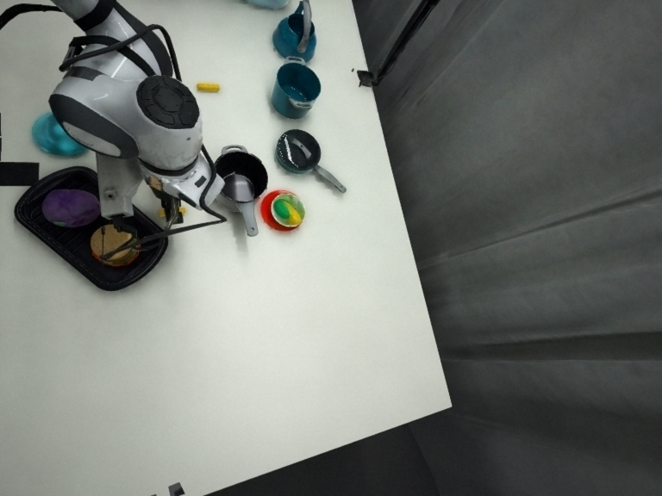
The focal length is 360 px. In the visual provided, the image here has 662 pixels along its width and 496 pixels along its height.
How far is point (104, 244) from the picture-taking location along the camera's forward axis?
63.5 centimetres

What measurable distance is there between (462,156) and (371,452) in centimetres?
130.0

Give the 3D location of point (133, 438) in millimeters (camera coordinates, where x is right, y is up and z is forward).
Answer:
(-350, -338, 630)

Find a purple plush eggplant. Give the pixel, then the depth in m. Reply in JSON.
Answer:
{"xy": [77, 213], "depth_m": 0.641}

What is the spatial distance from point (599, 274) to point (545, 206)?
19.1 centimetres

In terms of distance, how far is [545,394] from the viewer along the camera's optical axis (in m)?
0.913

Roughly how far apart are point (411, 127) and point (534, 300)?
0.662 meters

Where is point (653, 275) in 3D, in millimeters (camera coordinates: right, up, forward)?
(563, -49, 622)

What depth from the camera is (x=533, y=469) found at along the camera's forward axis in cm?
104.9

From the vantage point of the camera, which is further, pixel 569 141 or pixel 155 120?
pixel 569 141

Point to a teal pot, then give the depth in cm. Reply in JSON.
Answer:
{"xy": [304, 85], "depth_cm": 94.7}

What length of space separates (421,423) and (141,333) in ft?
4.170

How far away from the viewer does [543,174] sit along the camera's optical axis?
820 millimetres

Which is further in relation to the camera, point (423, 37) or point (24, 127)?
point (423, 37)

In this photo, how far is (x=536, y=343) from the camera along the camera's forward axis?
926 mm

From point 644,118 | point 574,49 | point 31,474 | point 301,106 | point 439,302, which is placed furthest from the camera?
point 439,302

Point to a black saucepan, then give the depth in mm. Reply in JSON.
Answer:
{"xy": [241, 186], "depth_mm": 830}

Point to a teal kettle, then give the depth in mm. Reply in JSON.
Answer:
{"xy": [298, 31], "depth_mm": 1020}

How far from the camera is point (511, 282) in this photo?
0.907 m

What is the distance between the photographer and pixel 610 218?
674 millimetres

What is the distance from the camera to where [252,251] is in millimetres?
801
